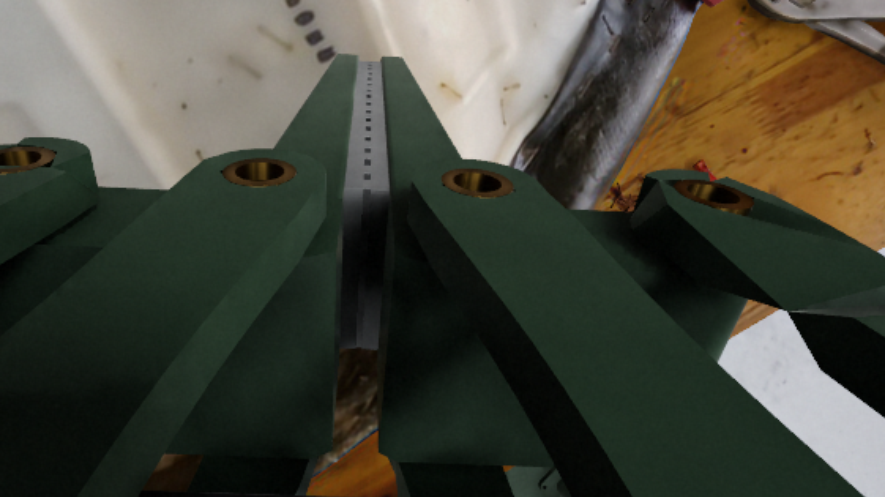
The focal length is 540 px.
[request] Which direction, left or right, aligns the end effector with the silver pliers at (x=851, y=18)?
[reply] right
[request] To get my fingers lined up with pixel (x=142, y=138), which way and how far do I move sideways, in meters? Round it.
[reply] 0.06 m to the left
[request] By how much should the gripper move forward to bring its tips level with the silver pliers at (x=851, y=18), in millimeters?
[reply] approximately 196 mm
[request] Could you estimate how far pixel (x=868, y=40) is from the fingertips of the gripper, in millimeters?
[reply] approximately 333 mm
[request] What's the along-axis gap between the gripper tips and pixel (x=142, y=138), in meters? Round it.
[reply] approximately 0.02 m
